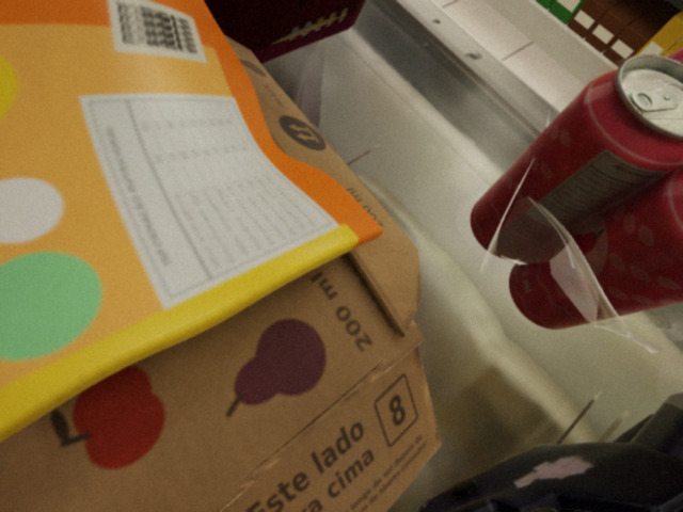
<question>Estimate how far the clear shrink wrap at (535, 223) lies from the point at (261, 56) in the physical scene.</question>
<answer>~29.2 centimetres.</answer>
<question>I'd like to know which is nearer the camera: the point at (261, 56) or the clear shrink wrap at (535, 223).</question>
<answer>The clear shrink wrap at (535, 223).</answer>
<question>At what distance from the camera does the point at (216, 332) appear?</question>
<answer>~13.9 centimetres.</answer>
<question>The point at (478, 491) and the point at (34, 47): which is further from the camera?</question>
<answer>The point at (478, 491).</answer>
